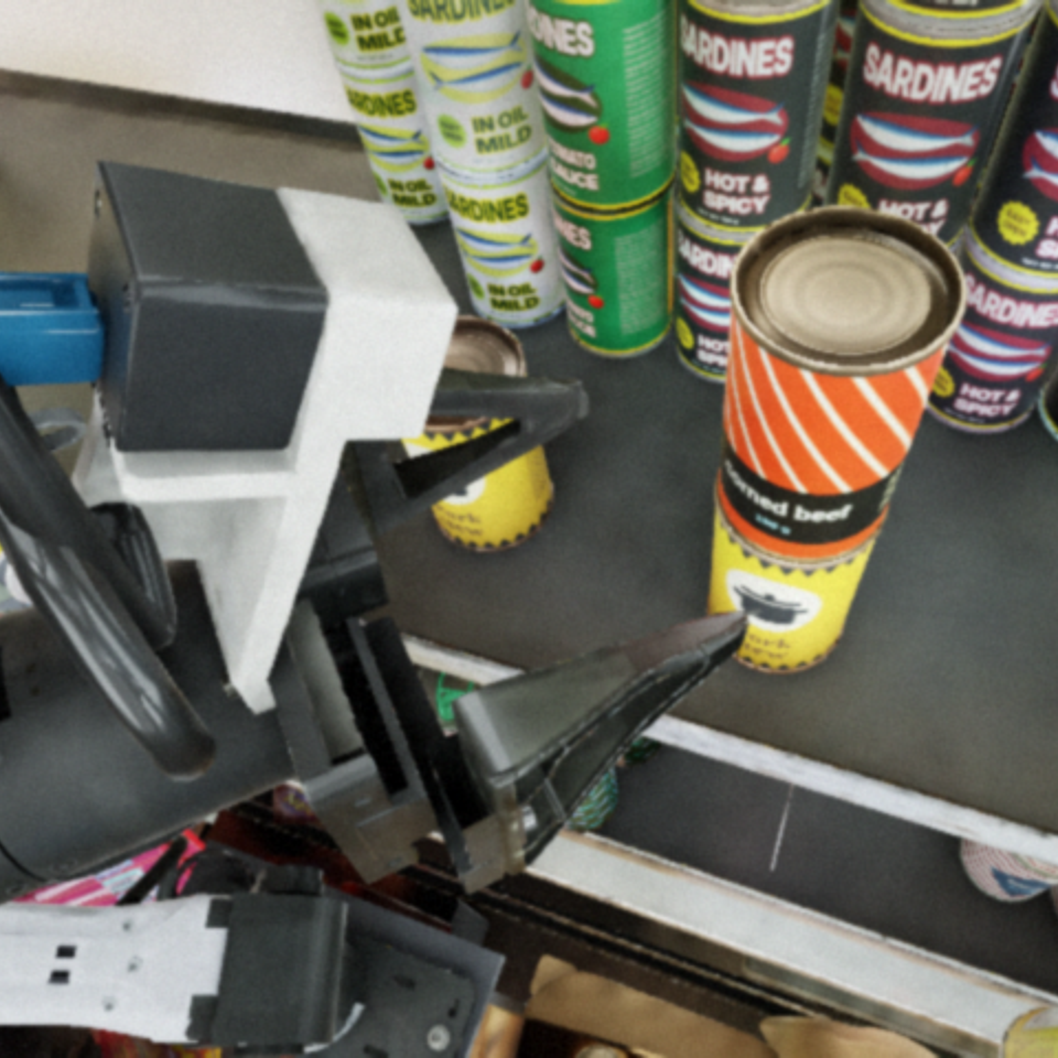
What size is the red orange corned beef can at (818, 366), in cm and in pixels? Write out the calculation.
Physical size ≈ 9.9 cm
Edge pixels: (750, 546), (879, 209)
Size in pixels = √((879 - 750)² + (546 - 209)²) = 361 px
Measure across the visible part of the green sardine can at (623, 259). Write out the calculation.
Physical size ≈ 5.0 cm
Edge pixels: (560, 261), (672, 259)
Size in pixels = √((672 - 560)² + (261 - 259)²) = 112 px
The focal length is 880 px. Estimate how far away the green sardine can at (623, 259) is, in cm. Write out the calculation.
Depth = focal length · physical size / size in pixels = 880 · 5.0 / 112 = 39.3 cm
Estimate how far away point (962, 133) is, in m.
0.279
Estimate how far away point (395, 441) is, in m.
0.415
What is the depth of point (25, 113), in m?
0.584
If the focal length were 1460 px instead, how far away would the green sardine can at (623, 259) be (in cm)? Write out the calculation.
Depth = focal length · physical size / size in pixels = 1460 · 5.0 / 112 = 65.2 cm
